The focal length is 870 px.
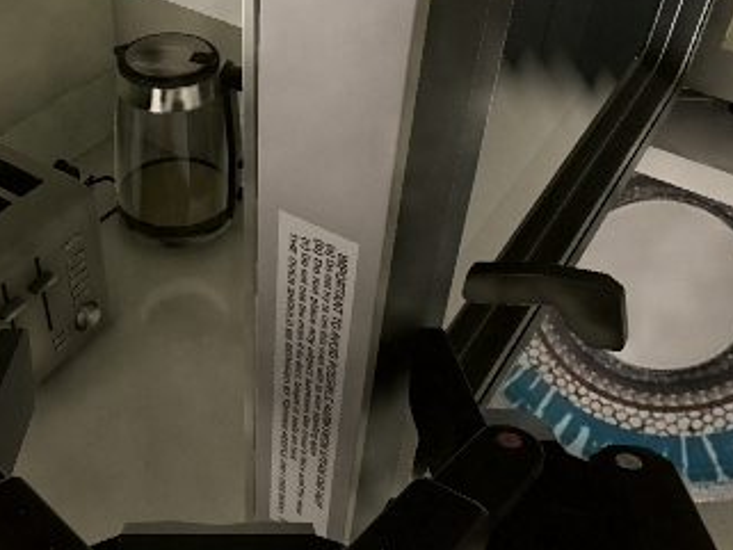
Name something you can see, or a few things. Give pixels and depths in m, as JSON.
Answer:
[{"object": "electric kettle", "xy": [174, 71], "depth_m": 1.014}]

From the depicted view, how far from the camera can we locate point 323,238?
15.2cm

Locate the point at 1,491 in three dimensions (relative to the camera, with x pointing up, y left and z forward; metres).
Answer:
(-0.033, 0.056, 0.129)

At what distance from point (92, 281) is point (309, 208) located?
89.4 cm

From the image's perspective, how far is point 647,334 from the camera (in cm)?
93.1

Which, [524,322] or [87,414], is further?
[87,414]

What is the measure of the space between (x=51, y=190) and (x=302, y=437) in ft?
2.651

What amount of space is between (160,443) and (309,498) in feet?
2.539

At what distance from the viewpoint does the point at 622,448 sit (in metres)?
0.159

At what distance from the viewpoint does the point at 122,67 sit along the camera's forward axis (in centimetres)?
102.1

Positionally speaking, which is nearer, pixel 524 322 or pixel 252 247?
pixel 252 247

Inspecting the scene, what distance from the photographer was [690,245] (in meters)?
0.903

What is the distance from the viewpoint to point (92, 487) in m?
0.893

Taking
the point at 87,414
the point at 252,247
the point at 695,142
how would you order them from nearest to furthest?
the point at 252,247 < the point at 695,142 < the point at 87,414

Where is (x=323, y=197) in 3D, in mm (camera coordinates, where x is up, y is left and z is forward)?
(13, 8, 146)

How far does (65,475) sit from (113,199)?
18.17 inches

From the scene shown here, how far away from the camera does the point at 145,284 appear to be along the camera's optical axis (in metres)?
1.110

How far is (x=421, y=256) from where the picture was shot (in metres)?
0.173
